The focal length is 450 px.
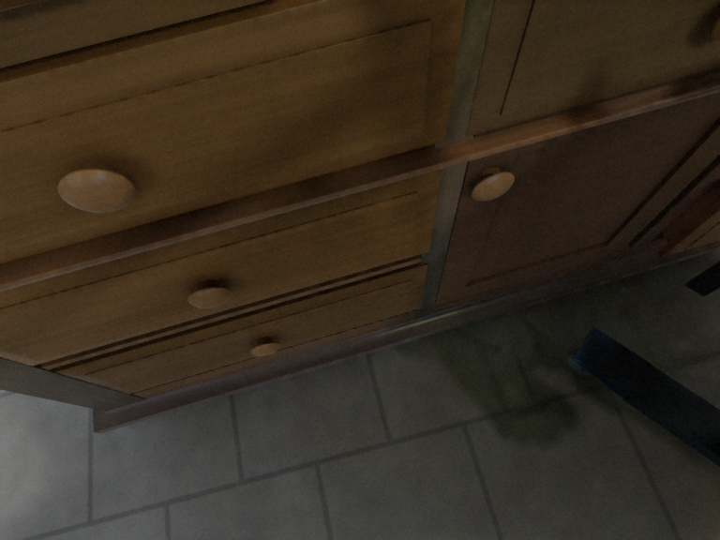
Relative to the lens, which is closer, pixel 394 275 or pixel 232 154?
pixel 232 154

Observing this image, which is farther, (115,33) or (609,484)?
(609,484)

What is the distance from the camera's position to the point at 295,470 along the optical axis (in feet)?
2.816

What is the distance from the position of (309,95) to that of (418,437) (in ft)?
2.388

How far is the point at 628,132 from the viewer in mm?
492

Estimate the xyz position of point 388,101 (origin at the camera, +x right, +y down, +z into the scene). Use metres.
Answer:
(0.021, -0.123, 0.329)

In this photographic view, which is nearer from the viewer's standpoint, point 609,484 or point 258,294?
point 258,294

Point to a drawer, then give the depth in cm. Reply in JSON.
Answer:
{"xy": [155, 357], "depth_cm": 64.9}

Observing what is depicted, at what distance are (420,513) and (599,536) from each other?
30.7 cm

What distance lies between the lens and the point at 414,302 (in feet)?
2.502

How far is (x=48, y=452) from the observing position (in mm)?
904

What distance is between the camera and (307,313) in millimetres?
660

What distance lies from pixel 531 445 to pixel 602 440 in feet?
0.431

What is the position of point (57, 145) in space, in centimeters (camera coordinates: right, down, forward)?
(-19.0, -7.8, 28.4)

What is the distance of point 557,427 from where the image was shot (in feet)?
2.809

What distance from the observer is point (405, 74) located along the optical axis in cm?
31.1

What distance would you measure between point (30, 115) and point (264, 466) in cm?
76.0

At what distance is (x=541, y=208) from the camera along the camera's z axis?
602 mm
